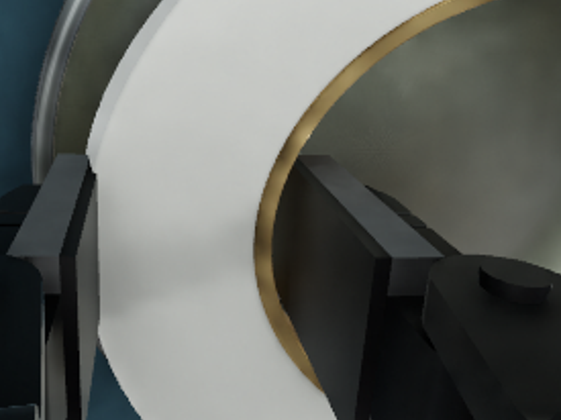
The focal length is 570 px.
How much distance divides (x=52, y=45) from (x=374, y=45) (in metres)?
0.051

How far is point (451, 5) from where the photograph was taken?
76 millimetres

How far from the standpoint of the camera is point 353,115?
0.396 feet

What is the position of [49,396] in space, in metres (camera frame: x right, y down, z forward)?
(-0.020, 0.016, 0.047)

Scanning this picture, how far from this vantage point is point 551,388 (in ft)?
0.135

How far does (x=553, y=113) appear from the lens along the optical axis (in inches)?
5.13

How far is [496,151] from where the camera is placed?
13.1 centimetres

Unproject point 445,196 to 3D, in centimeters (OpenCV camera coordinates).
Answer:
(3.3, -0.3, 13.3)

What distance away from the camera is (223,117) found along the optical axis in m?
0.074

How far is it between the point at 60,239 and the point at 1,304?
0.046 feet

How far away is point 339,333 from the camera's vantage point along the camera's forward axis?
6.8 cm

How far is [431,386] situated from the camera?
5.3 centimetres

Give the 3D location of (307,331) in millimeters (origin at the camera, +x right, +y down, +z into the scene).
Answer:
(3, 16, 79)

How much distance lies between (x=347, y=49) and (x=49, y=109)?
0.164 ft

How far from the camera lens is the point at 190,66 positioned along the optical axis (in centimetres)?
7.1
